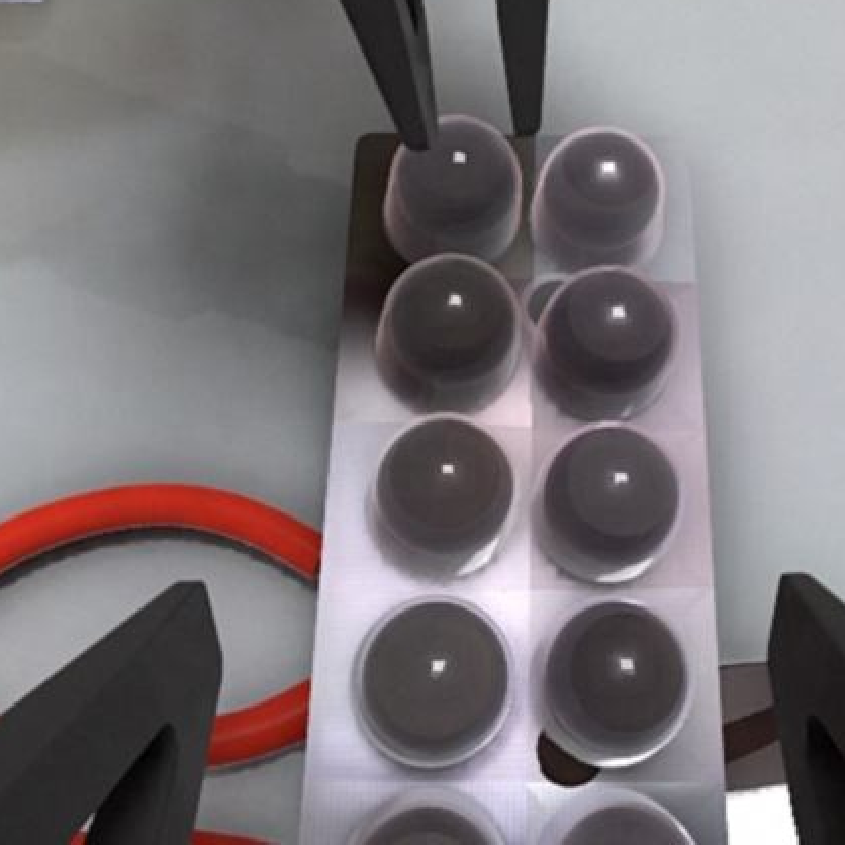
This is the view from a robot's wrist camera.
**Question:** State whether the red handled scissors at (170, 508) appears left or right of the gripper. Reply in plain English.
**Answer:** To line up with the red handled scissors at (170, 508), the gripper must shift left.

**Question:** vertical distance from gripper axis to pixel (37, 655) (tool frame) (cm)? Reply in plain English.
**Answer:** The vertical component of pixel (37, 655)'s offset from the gripper axis, in the wrist image, is 5.1 cm down.

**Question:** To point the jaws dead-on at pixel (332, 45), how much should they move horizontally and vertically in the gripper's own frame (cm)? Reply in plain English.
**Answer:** Centering the claw on pixel (332, 45) means moving it 4.5 cm left and 2.5 cm up.

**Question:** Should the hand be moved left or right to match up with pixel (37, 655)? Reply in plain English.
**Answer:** To line up with pixel (37, 655), the gripper must shift left.

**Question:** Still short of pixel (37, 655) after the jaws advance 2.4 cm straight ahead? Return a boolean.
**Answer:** true

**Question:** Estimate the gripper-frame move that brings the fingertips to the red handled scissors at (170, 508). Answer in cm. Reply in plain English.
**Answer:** Measured from the fingertips in the gripper frame, the red handled scissors at (170, 508) lie 6.1 cm left, 3.0 cm down and 5.7 cm forward.

